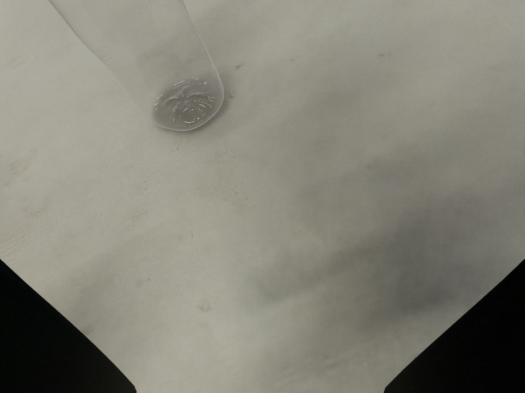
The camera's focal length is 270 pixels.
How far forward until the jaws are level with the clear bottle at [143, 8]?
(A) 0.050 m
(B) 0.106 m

(A)

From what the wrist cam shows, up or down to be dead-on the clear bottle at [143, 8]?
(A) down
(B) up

(B)

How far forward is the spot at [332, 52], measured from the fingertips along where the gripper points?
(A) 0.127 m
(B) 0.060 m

(A)

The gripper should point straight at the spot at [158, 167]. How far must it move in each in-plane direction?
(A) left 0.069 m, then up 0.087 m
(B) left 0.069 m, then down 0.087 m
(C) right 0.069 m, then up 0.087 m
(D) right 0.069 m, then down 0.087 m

(A)

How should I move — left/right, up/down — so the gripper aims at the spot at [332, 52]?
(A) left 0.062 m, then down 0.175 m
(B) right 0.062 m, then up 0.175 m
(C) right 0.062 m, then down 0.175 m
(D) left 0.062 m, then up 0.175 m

(B)

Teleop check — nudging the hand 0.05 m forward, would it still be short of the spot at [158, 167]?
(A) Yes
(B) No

(A)

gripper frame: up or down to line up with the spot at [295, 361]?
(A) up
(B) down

(B)

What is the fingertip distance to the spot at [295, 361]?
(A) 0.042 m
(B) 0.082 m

(B)

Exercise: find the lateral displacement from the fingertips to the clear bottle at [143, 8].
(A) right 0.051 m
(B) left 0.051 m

(B)

